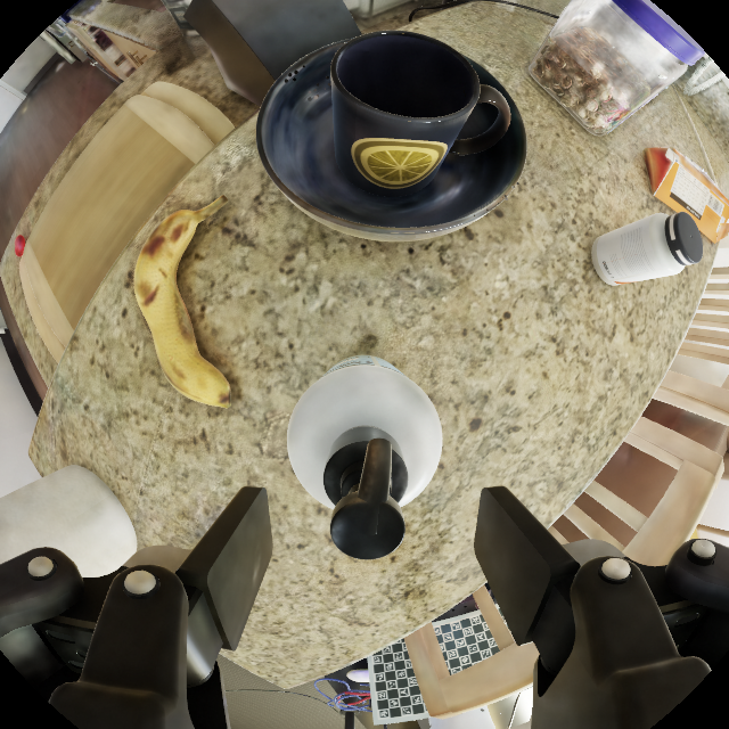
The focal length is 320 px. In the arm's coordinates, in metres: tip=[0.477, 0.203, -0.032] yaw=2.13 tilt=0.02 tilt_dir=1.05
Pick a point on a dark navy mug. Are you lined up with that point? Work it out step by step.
Dark navy mug: at (422, 99)
Where the gripper would land: (372, 499)
Error right in the picture ≈ 0.042 m
Error up in the picture ≈ 0.229 m
Picture right, in the arm's axes = (cos(yaw), sin(yaw)) = (cos(2.13), sin(2.13)) = (-0.531, 0.848)
Picture up, in the arm's axes = (-sin(yaw), cos(yaw)) = (-0.848, -0.531)
Move = error right × picture right + error up × picture up = 0.042 × (-0.531, 0.848) + 0.229 × (-0.848, -0.531) = (-0.216, -0.086) m
New position = tip + move = (0.477, 0.203) + (-0.216, -0.086) = (0.261, 0.117) m
Distance to move = √((-0.216)² + (-0.086)²) = 0.232 m
Lined up (within 0.02 m)? 0.232 ≥ 0.02, so no
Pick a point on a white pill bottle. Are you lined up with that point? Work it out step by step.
White pill bottle: at (635, 246)
Where the gripper would land: (372, 499)
Error right in the picture ≈ 0.212 m
Error up in the picture ≈ 0.126 m
Picture right, in the arm's axes = (cos(yaw), sin(yaw)) = (cos(2.13), sin(2.13)) = (-0.531, 0.848)
Picture up, in the arm's axes = (-sin(yaw), cos(yaw)) = (-0.848, -0.531)
Move = error right × picture right + error up × picture up = 0.212 × (-0.531, 0.848) + 0.126 × (-0.848, -0.531) = (-0.219, 0.113) m
New position = tip + move = (0.477, 0.203) + (-0.219, 0.113) = (0.258, 0.316) m
Distance to move = √((-0.219)² + 0.113²) = 0.246 m
Lined up (within 0.02 m)? 0.246 ≥ 0.02, so no
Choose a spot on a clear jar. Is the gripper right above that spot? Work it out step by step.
Clear jar: at (584, 84)
Where the gripper would land: (372, 499)
Error right in the picture ≈ 0.215 m
Error up in the picture ≈ 0.306 m
Picture right, in the arm's axes = (cos(yaw), sin(yaw)) = (cos(2.13), sin(2.13)) = (-0.531, 0.848)
Picture up, in the arm's axes = (-sin(yaw), cos(yaw)) = (-0.848, -0.531)
Move = error right × picture right + error up × picture up = 0.215 × (-0.531, 0.848) + 0.306 × (-0.848, -0.531) = (-0.374, 0.020) m
New position = tip + move = (0.477, 0.203) + (-0.374, 0.020) = (0.103, 0.223) m
Distance to move = √((-0.374)² + 0.020²) = 0.375 m
Lined up (within 0.02 m)? 0.375 ≥ 0.02, so no
